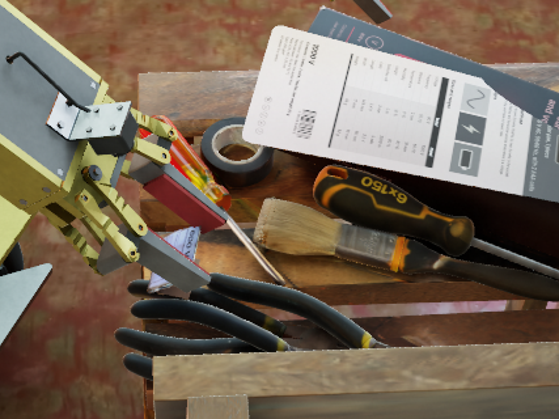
[request] I'd like the distance from the camera to the black-handled diagonal cutters seen at column 208, row 313. I need it in millimetres. Number only.
[reply] 980
[request] Can you tell how far the paintbrush seen at column 342, row 241 is from the camera? I need it in millimetres. Number only.
[reply] 1066
[request] What depth would a depth sensor at the camera report for the black pliers seen at column 321, row 314? I need it in millimetres. Number only.
[reply] 1009
[request] How much farther from the camera is the point at column 449, row 42 than the point at column 293, row 291? I need it in millimetres. Number only.
[reply] 1305
[request] Camera-to-point at column 204, row 238 range? I need it in millimetres. Number only.
[reply] 1083
[request] Do you think the point at column 118, row 33 or the point at column 278, row 283 is closer to the camera?
[reply] point at column 278, row 283
[request] Based on this photo, what's the distance between the paintbrush seen at column 342, row 241 and the black-handled diagonal cutters seen at column 208, row 313? I need it in millimetres. Number only.
[reply] 134
[request] How far does the camera sit from the point at column 416, row 18? I need it in millimetres. Number only.
[reply] 2353
